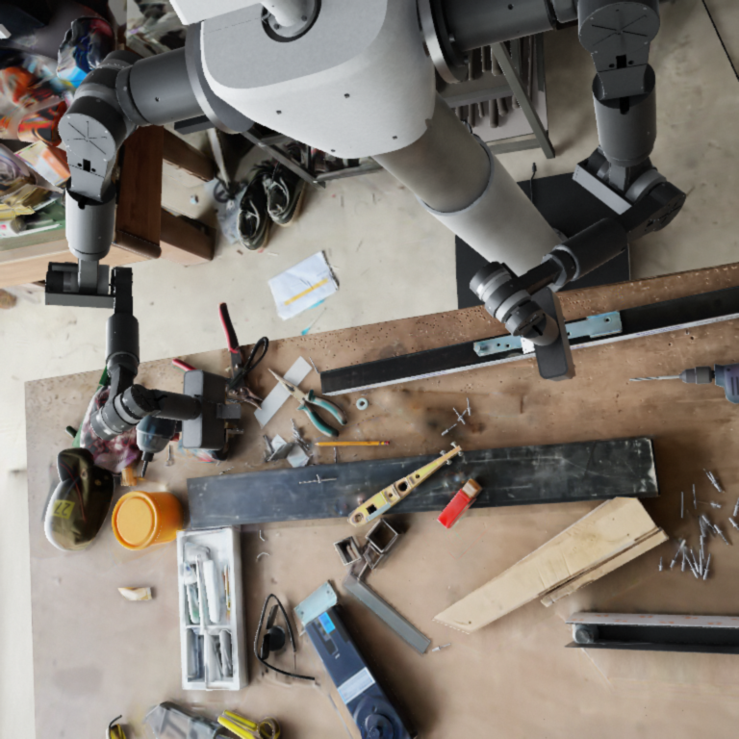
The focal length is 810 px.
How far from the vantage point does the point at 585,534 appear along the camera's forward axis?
1.383 m

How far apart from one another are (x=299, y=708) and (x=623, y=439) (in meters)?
0.839

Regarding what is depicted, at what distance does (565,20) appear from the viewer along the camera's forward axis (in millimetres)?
1027

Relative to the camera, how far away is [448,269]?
254.0cm

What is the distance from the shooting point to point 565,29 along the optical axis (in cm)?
246.9

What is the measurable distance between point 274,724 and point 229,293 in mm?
1619

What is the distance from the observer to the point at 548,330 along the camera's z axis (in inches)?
47.19

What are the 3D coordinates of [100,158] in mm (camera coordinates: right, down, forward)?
(-431, -338, 1292)

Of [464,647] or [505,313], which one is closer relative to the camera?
[505,313]

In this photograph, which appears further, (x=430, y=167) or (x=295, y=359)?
(x=295, y=359)

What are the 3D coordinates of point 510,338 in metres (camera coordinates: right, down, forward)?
(0.259, -0.058, 1.484)

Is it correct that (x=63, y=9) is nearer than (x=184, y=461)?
No

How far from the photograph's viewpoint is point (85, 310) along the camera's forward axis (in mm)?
3154

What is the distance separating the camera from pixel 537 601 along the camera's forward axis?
4.784 ft

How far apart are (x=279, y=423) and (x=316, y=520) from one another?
0.720 ft

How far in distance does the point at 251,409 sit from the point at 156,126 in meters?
1.046

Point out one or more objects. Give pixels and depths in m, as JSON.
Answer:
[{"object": "white tool tray", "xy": [226, 546], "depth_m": 1.721}, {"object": "long dark beam", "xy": [591, 476], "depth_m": 1.400}, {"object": "black glasses", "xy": [272, 636], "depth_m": 1.656}, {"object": "orange plastic tub", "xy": [151, 527], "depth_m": 1.711}, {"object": "light wooden block", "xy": [576, 552], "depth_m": 1.385}, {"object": "dark olive headgear", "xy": [70, 514], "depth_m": 1.840}]

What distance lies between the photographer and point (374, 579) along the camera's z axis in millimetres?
1593
